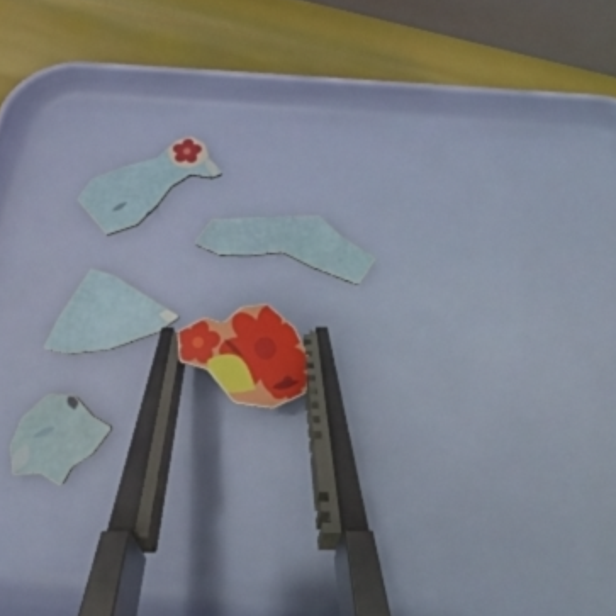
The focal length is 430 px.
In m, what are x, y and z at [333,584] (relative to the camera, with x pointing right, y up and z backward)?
(0.006, -0.084, -0.151)

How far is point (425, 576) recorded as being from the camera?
0.154m

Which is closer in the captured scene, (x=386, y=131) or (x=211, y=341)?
(x=211, y=341)

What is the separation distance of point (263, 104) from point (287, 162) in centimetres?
3.3

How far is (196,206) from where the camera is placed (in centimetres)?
17.4

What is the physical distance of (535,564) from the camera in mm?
159

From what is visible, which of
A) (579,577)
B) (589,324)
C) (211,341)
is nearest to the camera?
(211,341)

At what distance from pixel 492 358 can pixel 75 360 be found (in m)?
0.155

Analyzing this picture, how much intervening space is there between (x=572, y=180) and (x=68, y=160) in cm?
22.1

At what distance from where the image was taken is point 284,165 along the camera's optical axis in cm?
18.3

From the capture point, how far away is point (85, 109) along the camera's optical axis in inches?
7.07

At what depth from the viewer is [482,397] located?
0.169 meters

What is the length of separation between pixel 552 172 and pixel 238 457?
0.176m

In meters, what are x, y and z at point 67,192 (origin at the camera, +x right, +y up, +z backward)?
(-0.105, 0.051, -0.170)

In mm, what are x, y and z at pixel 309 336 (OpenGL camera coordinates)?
(-1, -7, -132)

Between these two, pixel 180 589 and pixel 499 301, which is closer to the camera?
pixel 180 589

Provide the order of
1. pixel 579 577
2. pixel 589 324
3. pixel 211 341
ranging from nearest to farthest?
pixel 211 341
pixel 579 577
pixel 589 324

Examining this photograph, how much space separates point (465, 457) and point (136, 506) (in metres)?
0.112

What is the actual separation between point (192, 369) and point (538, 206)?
0.158m

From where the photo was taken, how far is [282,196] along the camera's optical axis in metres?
0.179

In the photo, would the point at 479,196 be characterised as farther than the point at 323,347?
Yes

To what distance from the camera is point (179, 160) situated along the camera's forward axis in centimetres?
17.6

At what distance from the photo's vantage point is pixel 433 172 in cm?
18.9
